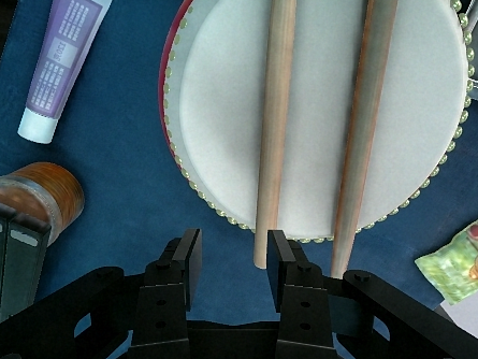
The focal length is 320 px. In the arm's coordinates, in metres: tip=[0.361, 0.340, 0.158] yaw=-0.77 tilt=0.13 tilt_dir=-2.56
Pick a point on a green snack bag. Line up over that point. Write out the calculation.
Green snack bag: pixel (473, 269)
Where the gripper would land: (238, 186)
Gap right in the picture ≈ 0.270 m
Gap up in the picture ≈ -0.129 m
Picture right, in the arm's axes = (cos(yaw), sin(yaw)) = (cos(-0.77), sin(-0.77)) = (0.718, -0.696)
Picture up, in the arm's axes = (-sin(yaw), cos(yaw)) = (0.696, 0.718)
Move = gap right × picture right + gap up × picture up = 0.270 × (0.718, -0.696) + (-0.129) × (0.696, 0.718) = (0.104, -0.281) m
Goal = tip + move = (0.361, 0.340) + (0.104, -0.281) = (0.465, 0.059) m
Distance to move = √(0.104² + (-0.281)²) = 0.300 m
Lined up before moving (within 0.02 m)? 0.300 ≥ 0.02, so no
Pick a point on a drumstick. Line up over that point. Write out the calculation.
Drumstick: pixel (370, 61)
Where the gripper would land: (238, 186)
Gap right in the picture ≈ 0.076 m
Gap up in the picture ≈ 0.087 m
Picture right, in the arm's axes = (cos(yaw), sin(yaw)) = (cos(-0.77), sin(-0.77)) = (0.718, -0.696)
Picture up, in the arm's axes = (-sin(yaw), cos(yaw)) = (0.696, 0.718)
Move = gap right × picture right + gap up × picture up = 0.076 × (0.718, -0.696) + 0.087 × (0.696, 0.718) = (0.115, 0.010) m
Goal = tip + move = (0.361, 0.340) + (0.115, 0.010) = (0.476, 0.350) m
Distance to move = √(0.115² + 0.010²) = 0.115 m
Lined up before moving (within 0.02 m)? 0.115 ≥ 0.02, so no
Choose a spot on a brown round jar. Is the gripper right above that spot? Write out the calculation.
Brown round jar: pixel (70, 187)
Where the gripper would land: (238, 186)
Gap right in the picture ≈ -0.186 m
Gap up in the picture ≈ -0.045 m
Picture right, in the arm's axes = (cos(yaw), sin(yaw)) = (cos(-0.77), sin(-0.77)) = (0.718, -0.696)
Picture up, in the arm's axes = (-sin(yaw), cos(yaw)) = (0.696, 0.718)
Move = gap right × picture right + gap up × picture up = -0.186 × (0.718, -0.696) + (-0.045) × (0.696, 0.718) = (-0.165, 0.097) m
Goal = tip + move = (0.361, 0.340) + (-0.165, 0.097) = (0.196, 0.437) m
Distance to move = √((-0.165)² + 0.097²) = 0.191 m
Lined up (within 0.02 m)? 0.191 ≥ 0.02, so no
